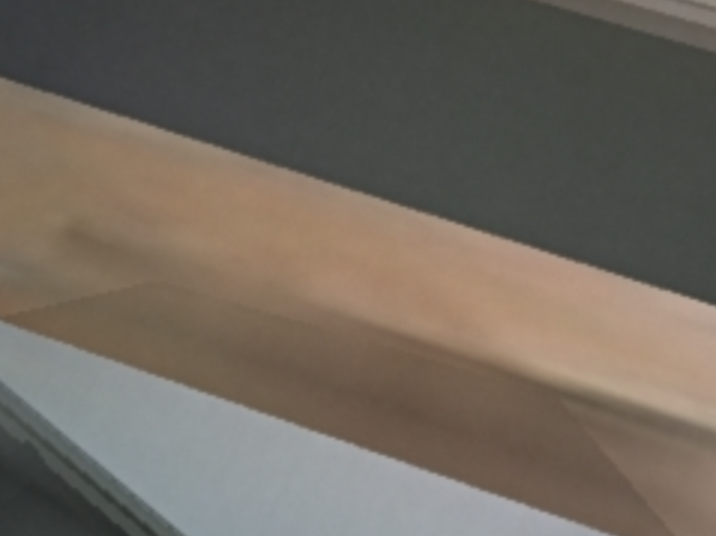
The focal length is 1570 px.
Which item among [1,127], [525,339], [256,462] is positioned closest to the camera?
[256,462]

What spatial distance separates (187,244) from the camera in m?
0.556

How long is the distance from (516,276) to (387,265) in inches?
1.75

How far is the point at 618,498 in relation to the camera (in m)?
0.495

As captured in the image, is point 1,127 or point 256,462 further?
point 1,127

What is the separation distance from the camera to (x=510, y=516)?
475 mm

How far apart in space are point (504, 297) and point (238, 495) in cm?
11.6

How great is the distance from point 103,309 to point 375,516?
0.128 meters

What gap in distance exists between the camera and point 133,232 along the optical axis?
560 millimetres

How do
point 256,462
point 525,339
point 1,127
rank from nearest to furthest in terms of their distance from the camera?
point 256,462 < point 525,339 < point 1,127

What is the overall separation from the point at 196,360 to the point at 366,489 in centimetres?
8.3

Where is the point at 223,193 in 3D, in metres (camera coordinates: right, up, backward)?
(-0.047, 0.026, -0.565)

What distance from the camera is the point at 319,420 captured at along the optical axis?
518 mm

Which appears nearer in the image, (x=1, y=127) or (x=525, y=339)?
(x=525, y=339)

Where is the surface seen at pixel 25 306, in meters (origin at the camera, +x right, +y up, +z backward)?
(-0.112, -0.014, -0.549)

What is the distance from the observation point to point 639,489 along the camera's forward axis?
1.627ft

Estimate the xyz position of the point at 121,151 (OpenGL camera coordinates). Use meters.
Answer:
(-0.084, 0.041, -0.578)

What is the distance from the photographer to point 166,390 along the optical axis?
0.507m

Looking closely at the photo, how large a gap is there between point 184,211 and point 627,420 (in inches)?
6.79

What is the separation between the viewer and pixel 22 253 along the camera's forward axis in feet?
1.837

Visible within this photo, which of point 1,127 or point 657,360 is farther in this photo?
point 1,127

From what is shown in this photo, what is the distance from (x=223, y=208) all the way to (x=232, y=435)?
9.8 centimetres

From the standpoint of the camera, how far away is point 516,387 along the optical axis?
0.518 meters
